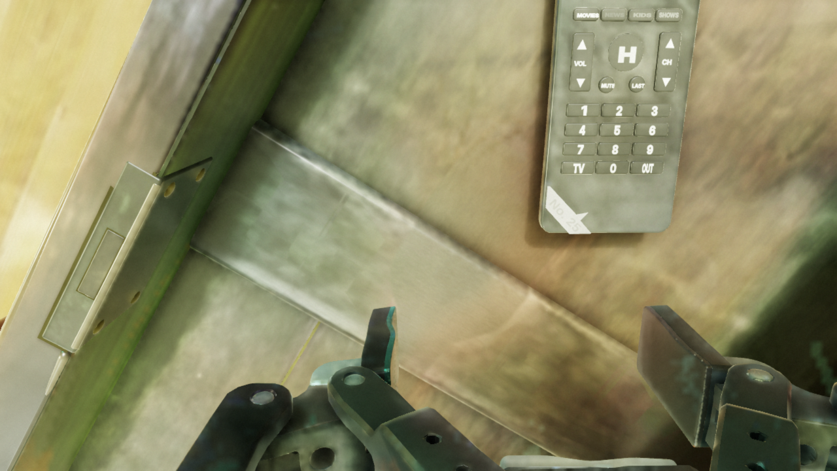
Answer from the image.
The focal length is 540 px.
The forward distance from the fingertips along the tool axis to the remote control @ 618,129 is 6 centimeters.
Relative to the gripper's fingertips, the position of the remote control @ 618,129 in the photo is higher.
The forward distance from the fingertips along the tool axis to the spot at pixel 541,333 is 8 centimeters.
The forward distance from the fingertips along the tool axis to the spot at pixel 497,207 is 9 centimeters.
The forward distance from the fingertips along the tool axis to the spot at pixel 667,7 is 7 centimeters.
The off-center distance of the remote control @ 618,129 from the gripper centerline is 5 centimeters right.
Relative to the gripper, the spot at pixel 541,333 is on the right.
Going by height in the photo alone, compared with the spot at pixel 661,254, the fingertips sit lower.
